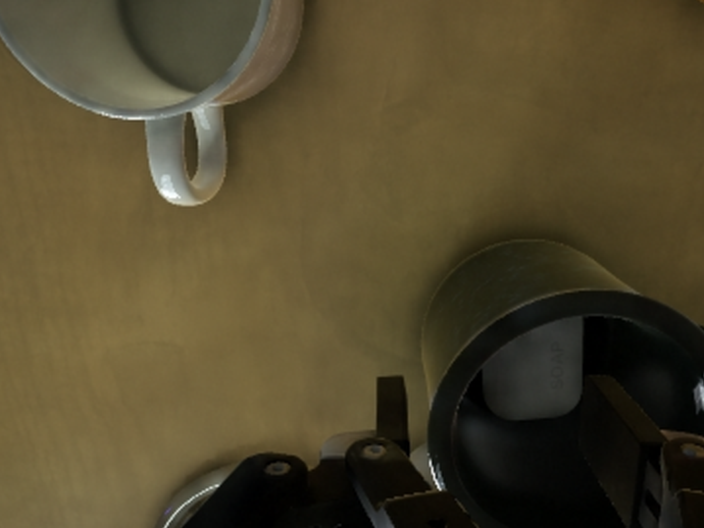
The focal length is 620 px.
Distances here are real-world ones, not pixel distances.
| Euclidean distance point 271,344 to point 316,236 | 6 cm |
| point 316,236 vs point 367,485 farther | point 316,236 |
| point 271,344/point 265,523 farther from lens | point 271,344 |
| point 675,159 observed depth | 26 cm |
